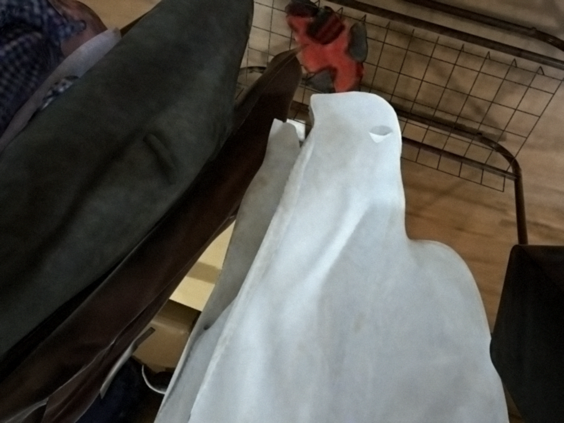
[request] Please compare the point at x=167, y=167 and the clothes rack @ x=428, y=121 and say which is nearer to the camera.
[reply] the point at x=167, y=167
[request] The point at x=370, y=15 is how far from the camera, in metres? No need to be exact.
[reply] 1.21 metres
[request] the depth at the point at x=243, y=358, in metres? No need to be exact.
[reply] 0.36 metres
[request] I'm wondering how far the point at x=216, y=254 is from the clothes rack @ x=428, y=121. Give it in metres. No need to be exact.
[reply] 0.69 metres
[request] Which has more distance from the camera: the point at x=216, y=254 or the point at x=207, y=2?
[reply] the point at x=216, y=254
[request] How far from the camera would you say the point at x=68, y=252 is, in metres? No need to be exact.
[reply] 0.34 metres
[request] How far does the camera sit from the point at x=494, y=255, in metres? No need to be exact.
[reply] 1.56 metres
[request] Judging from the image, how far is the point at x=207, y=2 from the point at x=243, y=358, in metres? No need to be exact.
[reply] 0.42 metres
